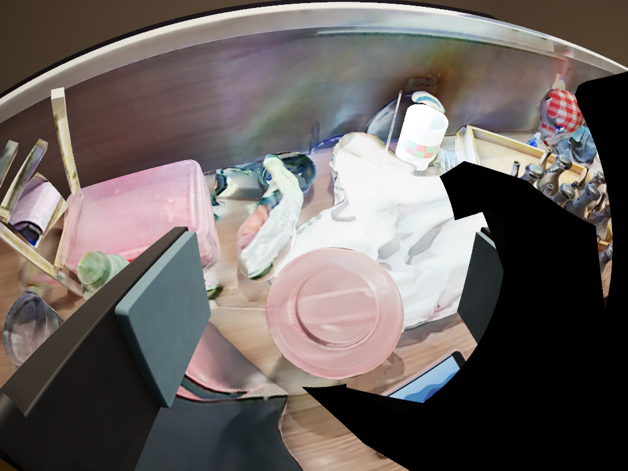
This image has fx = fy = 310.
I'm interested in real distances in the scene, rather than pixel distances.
- Compute the norm of the vector from point column 173, row 403 to point column 245, row 414.
- 8.3 cm
- In this picture, how far from the camera is point column 177, row 229?
- 7.9 cm
- Distance of point column 217, row 335 from the lens?
- 35.6 cm
- Give me the depth of point column 560, row 267.
- 1.4 cm
- How far would I have to move to get from point column 560, row 267 to point column 310, row 257 in a straight line?
- 25.9 cm
- Please verify whether the lens is less than 10 cm from point column 173, row 403. Return a boolean.
- false
